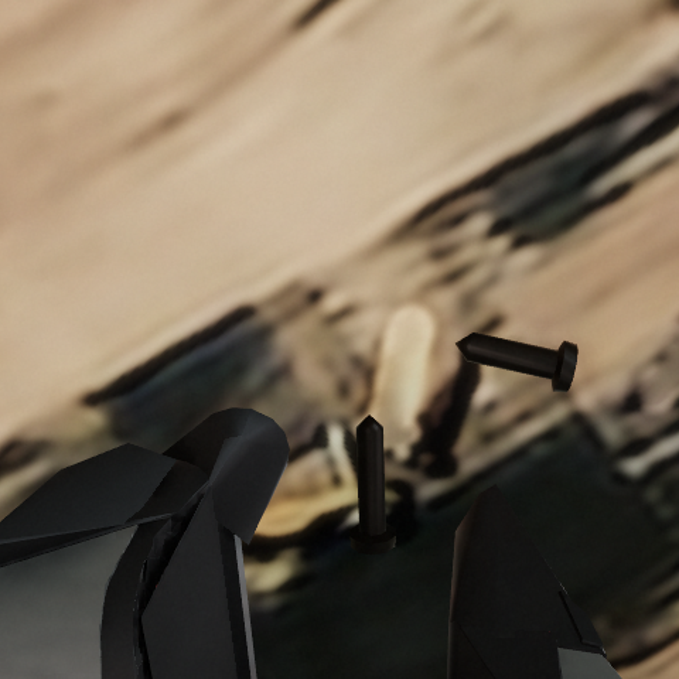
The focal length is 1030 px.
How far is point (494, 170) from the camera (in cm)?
12.4
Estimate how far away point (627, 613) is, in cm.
14.7
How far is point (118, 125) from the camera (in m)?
0.122
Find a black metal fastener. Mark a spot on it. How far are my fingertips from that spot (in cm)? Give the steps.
Where the fingertips would meet: pixel (365, 545), depth ≈ 12.9 cm
Black metal fastener: pixel (371, 468), depth ≈ 13.4 cm
Ahead = object depth − fingertip depth = 13.4 − 12.9 = 0.5 cm
Right of the fingertips ≈ 0.1 cm
Down from the fingertips ≈ -0.9 cm
Total distance = √(ahead² + right² + down²) = √(0.5² + 0.1² + (-0.9)²) = 1.0 cm
